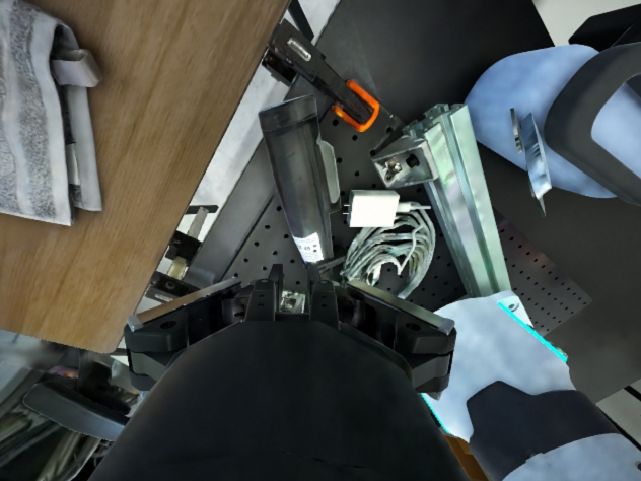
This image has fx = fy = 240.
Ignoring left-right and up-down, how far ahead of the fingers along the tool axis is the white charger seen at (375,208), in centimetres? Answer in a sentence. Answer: The forward distance from the fingertips along the gripper's axis to the white charger seen at (375,208) is 8 cm.
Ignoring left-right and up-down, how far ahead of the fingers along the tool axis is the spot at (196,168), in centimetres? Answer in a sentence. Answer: The forward distance from the fingertips along the gripper's axis to the spot at (196,168) is 8 cm.
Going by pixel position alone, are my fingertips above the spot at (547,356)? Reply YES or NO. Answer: YES.
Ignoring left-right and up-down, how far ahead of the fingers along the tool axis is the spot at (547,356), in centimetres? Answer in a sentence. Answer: The forward distance from the fingertips along the gripper's axis to the spot at (547,356) is 3 cm.
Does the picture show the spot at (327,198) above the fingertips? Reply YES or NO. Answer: YES.
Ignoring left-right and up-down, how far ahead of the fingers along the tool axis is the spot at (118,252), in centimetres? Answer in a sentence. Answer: The forward distance from the fingertips along the gripper's axis to the spot at (118,252) is 9 cm.
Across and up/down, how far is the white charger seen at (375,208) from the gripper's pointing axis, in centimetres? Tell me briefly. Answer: You'd move 8 cm to the right and 5 cm up.
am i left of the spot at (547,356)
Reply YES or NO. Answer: YES
